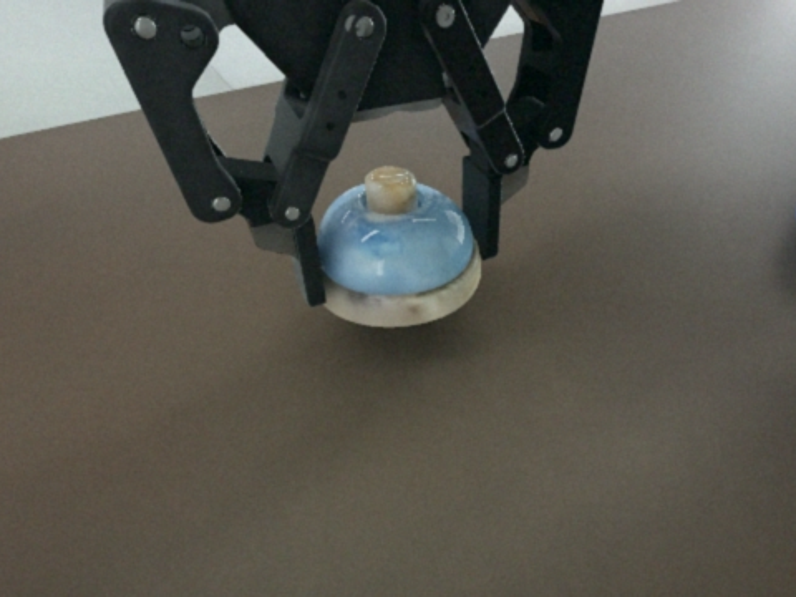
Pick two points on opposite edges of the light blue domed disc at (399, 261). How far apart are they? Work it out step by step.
Physical size ≈ 5.8 cm
Edges: (389, 165), (407, 326)
Size in the image = sqrt((407 - 389)^2 + (326 - 165)^2) = 162 px
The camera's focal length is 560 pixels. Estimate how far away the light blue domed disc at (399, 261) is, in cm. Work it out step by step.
Depth = focal length * physical size / size in the image = 560 * 5.8 / 162 = 20.0 cm
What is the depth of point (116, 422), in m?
0.192
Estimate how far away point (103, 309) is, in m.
0.236
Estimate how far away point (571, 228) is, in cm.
28.8
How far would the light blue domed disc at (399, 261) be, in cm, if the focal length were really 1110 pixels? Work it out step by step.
Depth = focal length * physical size / size in the image = 1110 * 5.8 / 162 = 39.7 cm
